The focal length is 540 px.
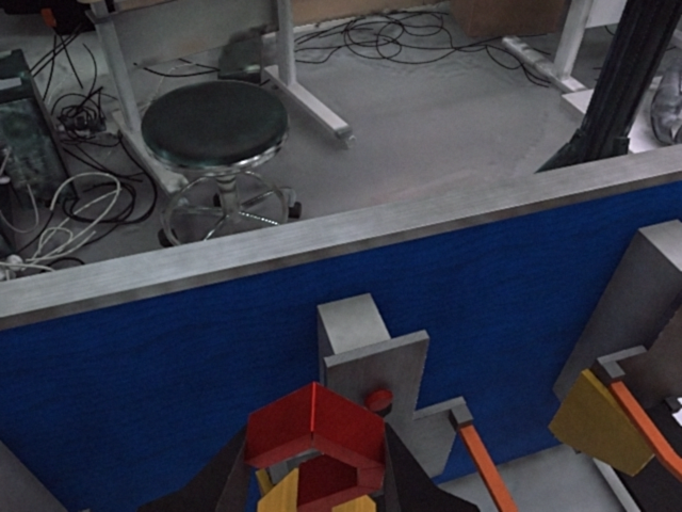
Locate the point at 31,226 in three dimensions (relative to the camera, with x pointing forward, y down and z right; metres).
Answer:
(1.561, -0.084, -0.887)

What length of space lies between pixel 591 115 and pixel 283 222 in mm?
781

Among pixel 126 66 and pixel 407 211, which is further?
pixel 126 66

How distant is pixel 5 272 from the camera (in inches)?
52.62

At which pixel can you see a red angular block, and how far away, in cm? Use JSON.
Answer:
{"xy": [285, 421], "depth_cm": 10.0}

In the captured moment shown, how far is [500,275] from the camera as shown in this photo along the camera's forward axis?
23.7cm

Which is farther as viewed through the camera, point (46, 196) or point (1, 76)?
point (46, 196)

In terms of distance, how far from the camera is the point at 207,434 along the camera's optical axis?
0.254 m

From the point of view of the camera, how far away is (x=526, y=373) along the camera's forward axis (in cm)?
31.6

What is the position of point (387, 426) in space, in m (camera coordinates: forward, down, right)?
(0.112, 0.035, 0.010)

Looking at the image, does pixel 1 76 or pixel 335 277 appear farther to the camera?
pixel 1 76

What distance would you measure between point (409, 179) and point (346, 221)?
155.9 centimetres

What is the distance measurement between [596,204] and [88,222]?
1555 millimetres

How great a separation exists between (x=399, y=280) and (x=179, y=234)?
141.2cm

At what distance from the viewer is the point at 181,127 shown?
114.6 centimetres

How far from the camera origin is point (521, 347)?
29.0 centimetres

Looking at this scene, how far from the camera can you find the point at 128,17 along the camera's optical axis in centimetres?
155.5

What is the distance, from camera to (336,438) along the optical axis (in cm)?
9.7
